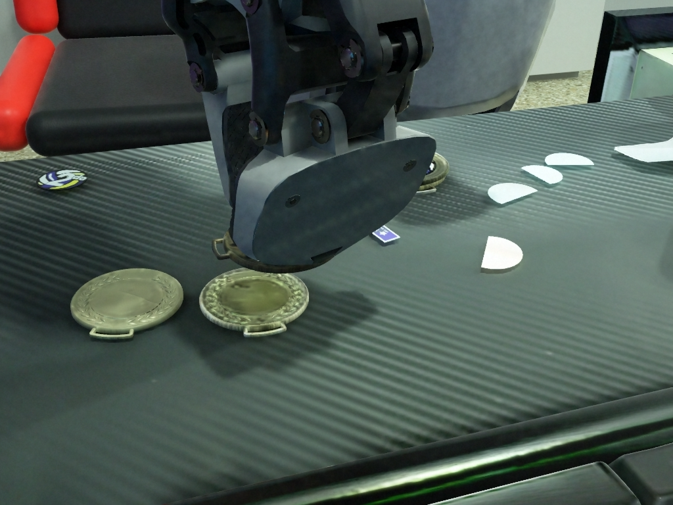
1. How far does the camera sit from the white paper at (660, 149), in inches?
14.6 inches
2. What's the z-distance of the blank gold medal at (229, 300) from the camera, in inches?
10.5 inches
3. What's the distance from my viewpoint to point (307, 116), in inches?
8.0 inches
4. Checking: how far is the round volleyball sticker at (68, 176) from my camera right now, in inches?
13.8 inches
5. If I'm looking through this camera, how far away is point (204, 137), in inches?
52.1 inches
